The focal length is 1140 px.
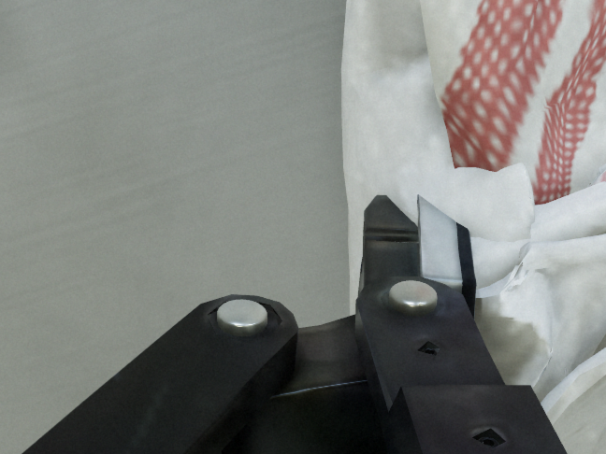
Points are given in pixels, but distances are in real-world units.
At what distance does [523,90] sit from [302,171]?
123 mm

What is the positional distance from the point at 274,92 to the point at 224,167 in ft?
0.071

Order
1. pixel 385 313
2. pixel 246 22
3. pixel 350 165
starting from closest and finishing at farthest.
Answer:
pixel 385 313 → pixel 350 165 → pixel 246 22

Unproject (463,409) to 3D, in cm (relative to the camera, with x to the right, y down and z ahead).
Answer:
(1.4, 1.6, 9.7)

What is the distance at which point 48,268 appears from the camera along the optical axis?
27.0 cm

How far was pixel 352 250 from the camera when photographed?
178 millimetres

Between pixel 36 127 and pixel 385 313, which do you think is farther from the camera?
pixel 36 127

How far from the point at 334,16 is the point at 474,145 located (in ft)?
0.348

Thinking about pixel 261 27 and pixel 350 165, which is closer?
pixel 350 165

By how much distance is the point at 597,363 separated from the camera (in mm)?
130

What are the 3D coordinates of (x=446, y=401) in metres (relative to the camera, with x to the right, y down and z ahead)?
(0.012, 0.015, 0.098)

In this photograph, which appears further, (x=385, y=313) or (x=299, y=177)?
(x=299, y=177)

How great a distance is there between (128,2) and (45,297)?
7.7cm

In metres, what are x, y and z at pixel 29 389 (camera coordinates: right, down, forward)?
(-0.068, 0.040, 0.287)

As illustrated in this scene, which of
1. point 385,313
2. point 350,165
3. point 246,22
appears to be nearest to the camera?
point 385,313

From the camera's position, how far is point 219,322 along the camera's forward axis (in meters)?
0.116

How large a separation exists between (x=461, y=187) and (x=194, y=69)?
11.5 centimetres

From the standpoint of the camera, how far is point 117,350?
280 mm

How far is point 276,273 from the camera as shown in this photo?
268mm

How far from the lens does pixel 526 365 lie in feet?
0.450

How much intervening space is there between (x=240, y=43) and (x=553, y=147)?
0.375 feet

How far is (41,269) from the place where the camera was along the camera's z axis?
27.1 cm

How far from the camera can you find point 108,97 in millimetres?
250
